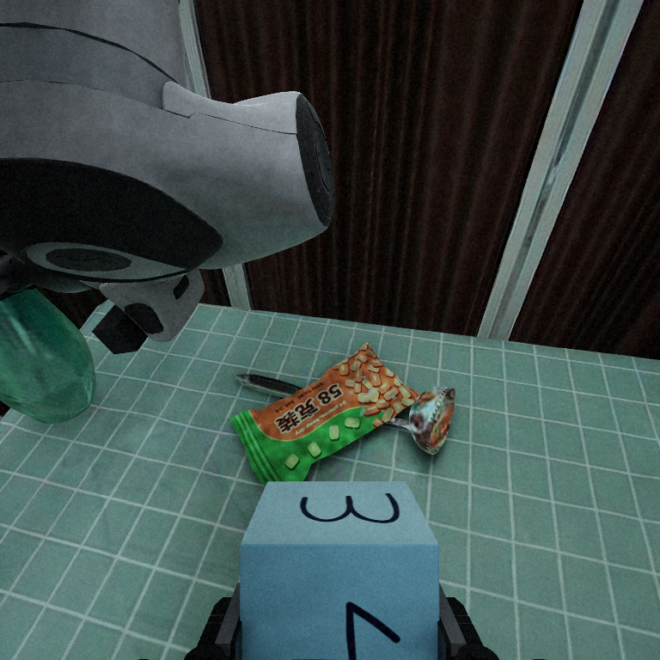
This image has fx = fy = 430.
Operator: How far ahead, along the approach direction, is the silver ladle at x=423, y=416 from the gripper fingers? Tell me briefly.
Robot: About 0.246 meters.
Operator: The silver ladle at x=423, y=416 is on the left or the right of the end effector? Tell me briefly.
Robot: right
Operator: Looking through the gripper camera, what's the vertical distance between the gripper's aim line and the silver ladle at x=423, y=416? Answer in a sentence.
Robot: It's 0.031 meters up.
